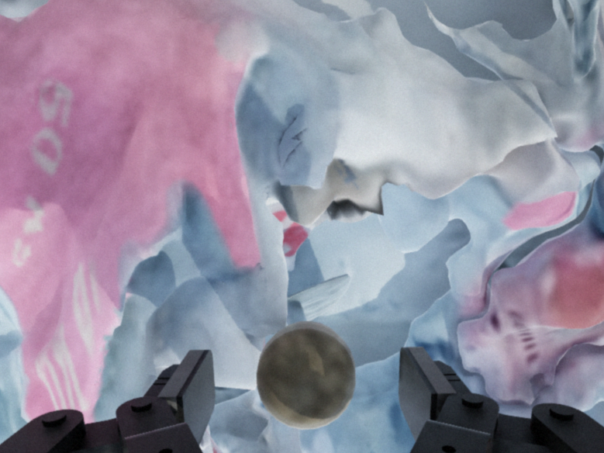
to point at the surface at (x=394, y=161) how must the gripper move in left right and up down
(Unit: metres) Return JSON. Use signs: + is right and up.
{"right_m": 0.041, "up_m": 0.073}

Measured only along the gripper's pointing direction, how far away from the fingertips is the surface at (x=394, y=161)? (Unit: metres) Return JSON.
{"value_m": 0.077}

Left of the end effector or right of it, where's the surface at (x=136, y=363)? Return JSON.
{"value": "left"}

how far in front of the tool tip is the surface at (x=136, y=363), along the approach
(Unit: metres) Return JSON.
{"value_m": 0.036}

